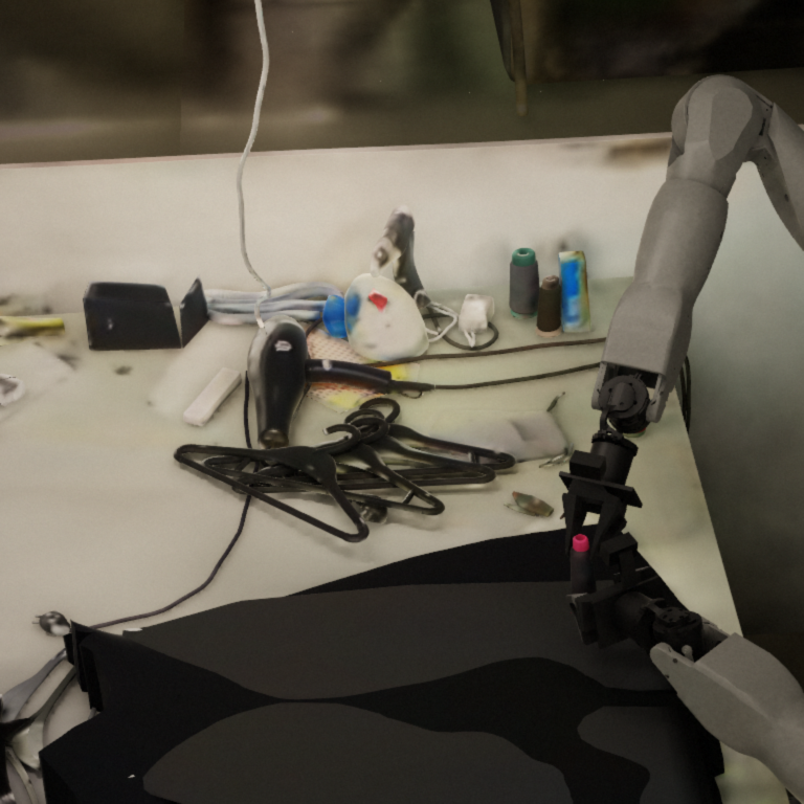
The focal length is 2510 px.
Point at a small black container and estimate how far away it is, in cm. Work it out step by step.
Pixel: (128, 304)
Edge pixels: (84, 317), (208, 310)
Size in the image = √((208 - 84)² + (317 - 310)²) = 124 px
True size ≈ 20.5 cm
Depth = focal length · true size / size in the image = 2510 · 20.5 / 124 = 415.0 cm
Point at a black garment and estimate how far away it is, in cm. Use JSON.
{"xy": [294, 663], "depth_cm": 332.0}
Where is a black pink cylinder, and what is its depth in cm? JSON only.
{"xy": [581, 570], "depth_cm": 327.4}
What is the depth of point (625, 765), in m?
3.159
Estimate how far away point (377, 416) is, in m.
3.866
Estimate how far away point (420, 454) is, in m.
3.766
